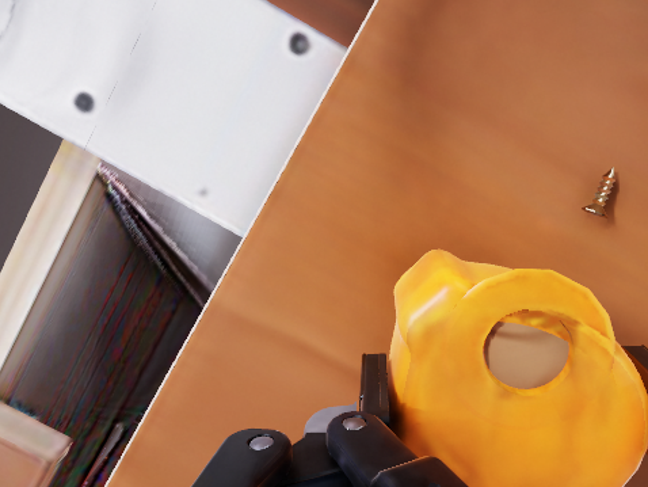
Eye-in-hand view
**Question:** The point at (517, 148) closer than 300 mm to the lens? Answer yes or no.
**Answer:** Yes.

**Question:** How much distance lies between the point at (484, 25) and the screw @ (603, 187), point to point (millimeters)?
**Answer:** About 63 mm.

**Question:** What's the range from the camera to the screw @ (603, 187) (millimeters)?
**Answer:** Roughly 171 mm.

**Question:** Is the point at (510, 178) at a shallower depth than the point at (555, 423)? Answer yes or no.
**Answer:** No.

